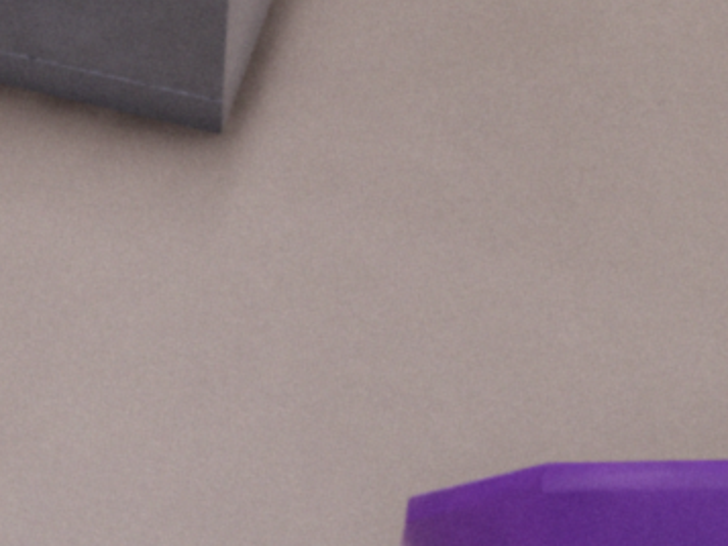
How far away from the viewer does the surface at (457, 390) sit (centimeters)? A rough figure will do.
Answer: 20
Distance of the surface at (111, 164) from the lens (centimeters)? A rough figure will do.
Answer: 21
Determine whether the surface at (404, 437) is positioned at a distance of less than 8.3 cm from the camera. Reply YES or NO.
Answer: NO
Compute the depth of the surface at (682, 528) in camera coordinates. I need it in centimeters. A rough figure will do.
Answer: 11
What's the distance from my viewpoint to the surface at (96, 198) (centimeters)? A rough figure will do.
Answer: 21
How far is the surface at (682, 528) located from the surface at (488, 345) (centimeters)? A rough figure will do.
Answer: 9
